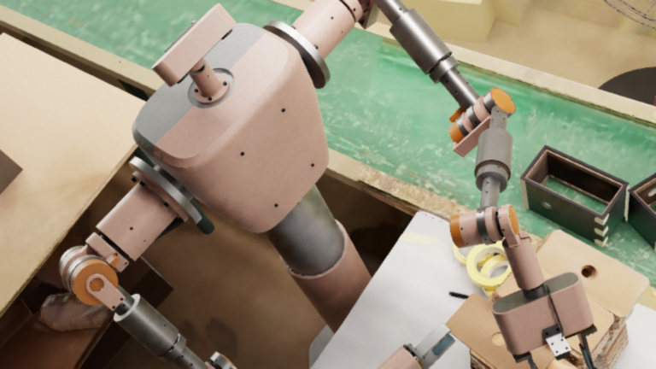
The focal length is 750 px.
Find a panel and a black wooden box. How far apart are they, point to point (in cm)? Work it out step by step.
Panel: pixel (623, 285), depth ~ 134.1 cm
Black wooden box: pixel (613, 213), depth ~ 167.3 cm
Offset across the image ~ 15.7 cm
Depth offset = 167.3 - 134.1 = 33.2 cm
Straight-line distance = sqrt(offset across the image**2 + depth offset**2) = sqrt(15.7**2 + 33.2**2) = 36.7 cm
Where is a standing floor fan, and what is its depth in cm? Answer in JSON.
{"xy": [642, 14], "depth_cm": 193.4}
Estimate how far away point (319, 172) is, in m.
1.543
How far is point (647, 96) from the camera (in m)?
2.692
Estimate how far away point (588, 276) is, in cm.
141.3
